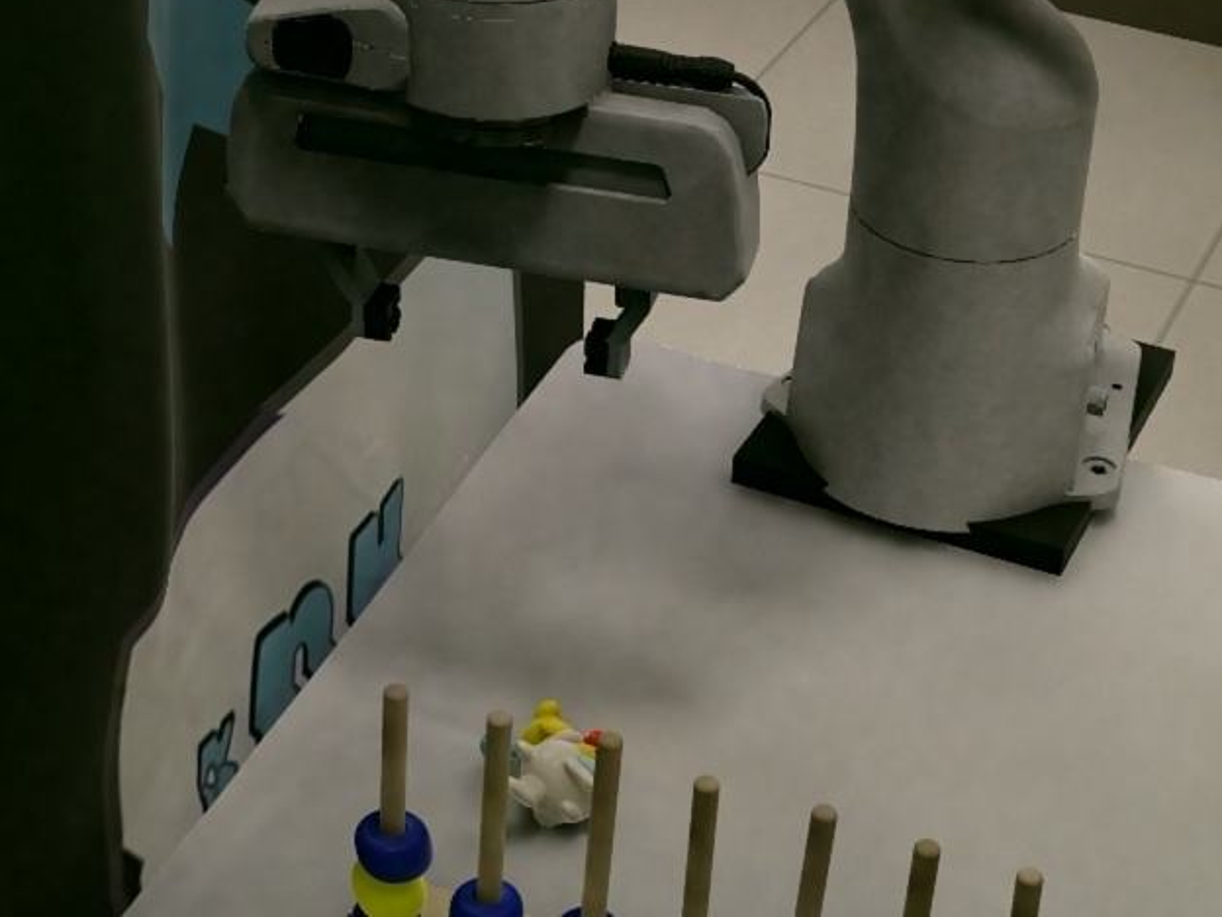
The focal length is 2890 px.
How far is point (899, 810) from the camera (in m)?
1.23
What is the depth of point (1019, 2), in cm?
131.7
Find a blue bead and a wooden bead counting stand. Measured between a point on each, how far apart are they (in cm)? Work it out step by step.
Blue bead: pixel (416, 841), depth ≈ 109.1 cm
Wooden bead counting stand: pixel (502, 755), depth ≈ 105.0 cm
Gap in the image plane ≈ 5.2 cm
Depth gap = 109.1 - 105.0 = 4.1 cm
Total distance = √(gap in the image plane² + depth gap²) = √(5.2² + 4.1²) = 6.6 cm
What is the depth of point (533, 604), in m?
1.34
